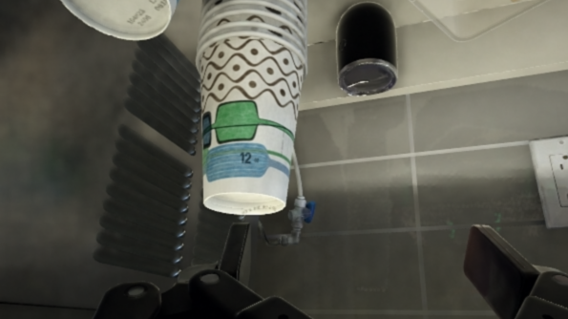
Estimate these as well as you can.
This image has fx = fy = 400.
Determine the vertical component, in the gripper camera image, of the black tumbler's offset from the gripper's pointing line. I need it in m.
0.060 m up

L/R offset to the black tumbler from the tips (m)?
0.079 m to the right

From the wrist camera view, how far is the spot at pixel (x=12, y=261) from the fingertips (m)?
0.182 m

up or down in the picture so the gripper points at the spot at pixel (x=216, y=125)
up

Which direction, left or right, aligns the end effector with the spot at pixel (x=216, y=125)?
left

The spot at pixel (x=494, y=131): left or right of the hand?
right

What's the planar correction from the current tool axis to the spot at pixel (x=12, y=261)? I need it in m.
0.174 m to the left, 0.033 m down

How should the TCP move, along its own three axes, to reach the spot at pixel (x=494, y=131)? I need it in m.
0.251 m to the right, 0.037 m down, 0.354 m forward

